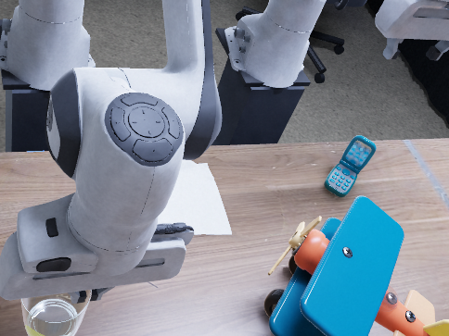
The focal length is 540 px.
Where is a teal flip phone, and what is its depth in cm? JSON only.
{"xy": [340, 177], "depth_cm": 105.6}
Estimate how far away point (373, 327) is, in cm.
85.6
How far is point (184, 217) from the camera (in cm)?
90.0
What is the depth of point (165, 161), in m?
0.448
